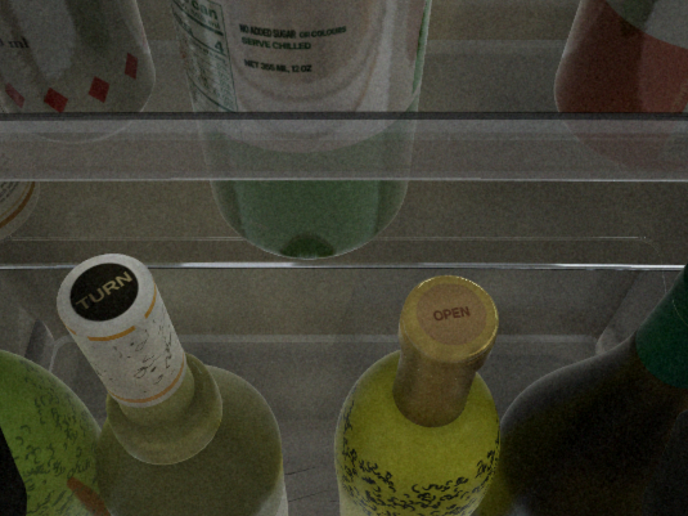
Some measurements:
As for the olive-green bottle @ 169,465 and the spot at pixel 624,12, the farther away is the olive-green bottle @ 169,465.
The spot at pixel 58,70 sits 9 in from the camera.
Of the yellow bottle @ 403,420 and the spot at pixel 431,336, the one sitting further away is the yellow bottle @ 403,420.
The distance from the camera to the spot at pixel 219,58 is 7 in.
